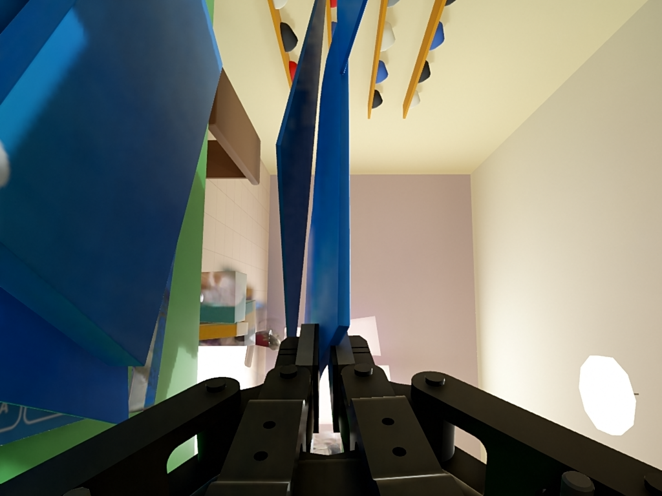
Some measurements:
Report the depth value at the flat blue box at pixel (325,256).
6.5 inches.
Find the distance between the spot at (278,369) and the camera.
4.5 inches.
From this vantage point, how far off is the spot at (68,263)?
6.7 inches.
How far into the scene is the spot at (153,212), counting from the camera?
9.8 inches.
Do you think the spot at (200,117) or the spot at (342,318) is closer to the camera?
The spot at (342,318).
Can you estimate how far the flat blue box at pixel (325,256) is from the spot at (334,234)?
0.7 inches.
